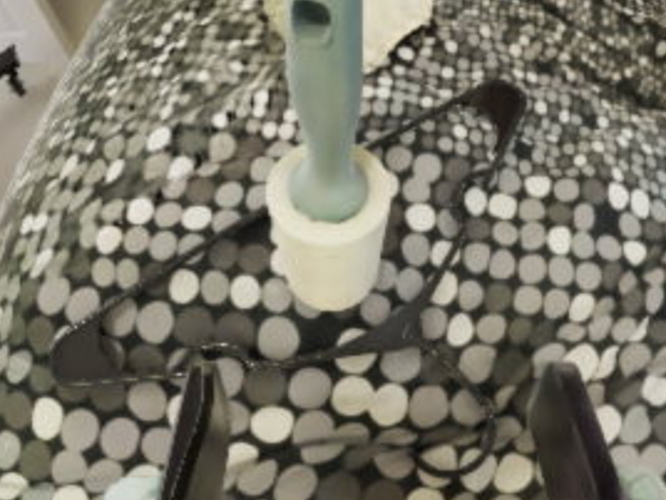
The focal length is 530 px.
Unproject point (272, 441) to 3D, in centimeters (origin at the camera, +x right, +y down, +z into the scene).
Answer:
(-4.1, 12.7, 33.5)

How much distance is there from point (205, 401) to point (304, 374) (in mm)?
251

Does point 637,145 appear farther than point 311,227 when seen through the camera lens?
Yes

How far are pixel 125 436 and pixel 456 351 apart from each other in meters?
0.24

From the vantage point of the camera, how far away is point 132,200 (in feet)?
1.24

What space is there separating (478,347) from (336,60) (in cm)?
25.2

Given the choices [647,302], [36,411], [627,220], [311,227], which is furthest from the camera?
[627,220]

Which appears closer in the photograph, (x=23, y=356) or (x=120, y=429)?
(x=120, y=429)

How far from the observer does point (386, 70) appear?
16.74 inches

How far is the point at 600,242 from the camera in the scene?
14.67 inches

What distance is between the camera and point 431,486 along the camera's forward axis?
32.1cm

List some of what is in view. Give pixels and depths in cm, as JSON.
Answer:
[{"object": "lint roller", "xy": [314, 182], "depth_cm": 24.1}, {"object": "black coat hanger", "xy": [88, 366], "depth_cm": 32.1}]

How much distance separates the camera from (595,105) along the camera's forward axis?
436mm

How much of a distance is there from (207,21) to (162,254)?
0.23m

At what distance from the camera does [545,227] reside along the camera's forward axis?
0.38m

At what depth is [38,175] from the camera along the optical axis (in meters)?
0.44

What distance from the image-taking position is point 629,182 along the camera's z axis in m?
0.39

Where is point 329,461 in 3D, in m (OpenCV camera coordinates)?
(-0.003, 0.132, 0.312)
